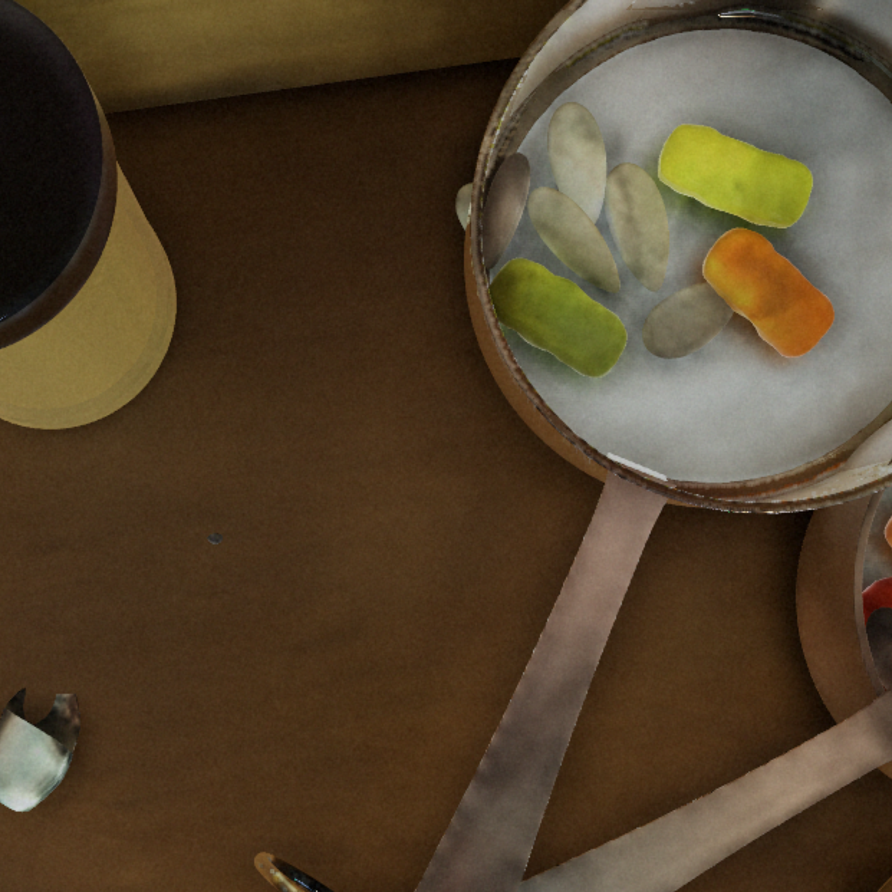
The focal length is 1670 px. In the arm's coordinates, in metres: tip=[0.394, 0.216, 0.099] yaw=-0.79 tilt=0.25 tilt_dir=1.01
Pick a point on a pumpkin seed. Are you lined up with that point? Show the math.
Pumpkin seed: at (691, 323)
Where the gripper would land: (395, 691)
Error right in the image ≈ 0.048 m
Error up in the image ≈ 0.060 m
Image right, in the arm's axes = (cos(yaw), sin(yaw)) = (cos(-0.79), sin(-0.79)) = (0.704, -0.710)
Image up, in the arm's axes = (-sin(yaw), cos(yaw)) = (0.710, 0.704)
Move = error right × image right + error up × image up = 0.048 × (0.704, -0.710) + 0.060 × (0.710, 0.704) = (0.076, 0.008) m
New position = tip + move = (0.394, 0.216) + (0.076, 0.008) = (0.470, 0.224) m
Distance to move = √(0.076² + 0.008²) = 0.076 m
Lined up (within 0.02 m)? 0.076 ≥ 0.02, so no
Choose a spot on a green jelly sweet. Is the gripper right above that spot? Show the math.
Green jelly sweet: at (573, 342)
Where the gripper would land: (395, 691)
Error right in the image ≈ 0.029 m
Error up in the image ≈ 0.056 m
Image right, in the arm's axes = (cos(yaw), sin(yaw)) = (cos(-0.79), sin(-0.79)) = (0.704, -0.710)
Image up, in the arm's axes = (-sin(yaw), cos(yaw)) = (0.710, 0.704)
Move = error right × image right + error up × image up = 0.029 × (0.704, -0.710) + 0.056 × (0.710, 0.704) = (0.060, 0.019) m
New position = tip + move = (0.394, 0.216) + (0.060, 0.019) = (0.454, 0.235) m
Distance to move = √(0.060² + 0.019²) = 0.063 m
Lined up (within 0.02 m)? 0.063 ≥ 0.02, so no
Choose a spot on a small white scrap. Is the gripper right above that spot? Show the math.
Small white scrap: at (25, 757)
Where the gripper would land: (395, 691)
Error right in the image ≈ -0.060 m
Error up in the image ≈ -0.011 m
Image right, in the arm's axes = (cos(yaw), sin(yaw)) = (cos(-0.79), sin(-0.79)) = (0.704, -0.710)
Image up, in the arm's axes = (-sin(yaw), cos(yaw)) = (0.710, 0.704)
Move = error right × image right + error up × image up = -0.060 × (0.704, -0.710) + (-0.011) × (0.710, 0.704) = (-0.050, 0.035) m
New position = tip + move = (0.394, 0.216) + (-0.050, 0.035) = (0.344, 0.251) m
Distance to move = √((-0.050)² + 0.035²) = 0.061 m
Lined up (within 0.02 m)? 0.061 ≥ 0.02, so no
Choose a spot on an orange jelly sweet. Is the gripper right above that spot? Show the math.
Orange jelly sweet: at (734, 259)
Where the gripper would land: (395, 691)
Error right in the image ≈ 0.053 m
Error up in the image ≈ 0.068 m
Image right, in the arm's axes = (cos(yaw), sin(yaw)) = (cos(-0.79), sin(-0.79)) = (0.704, -0.710)
Image up, in the arm's axes = (-sin(yaw), cos(yaw)) = (0.710, 0.704)
Move = error right × image right + error up × image up = 0.053 × (0.704, -0.710) + 0.068 × (0.710, 0.704) = (0.086, 0.010) m
New position = tip + move = (0.394, 0.216) + (0.086, 0.010) = (0.480, 0.226) m
Distance to move = √(0.086² + 0.010²) = 0.087 m
Lined up (within 0.02 m)? 0.087 ≥ 0.02, so no
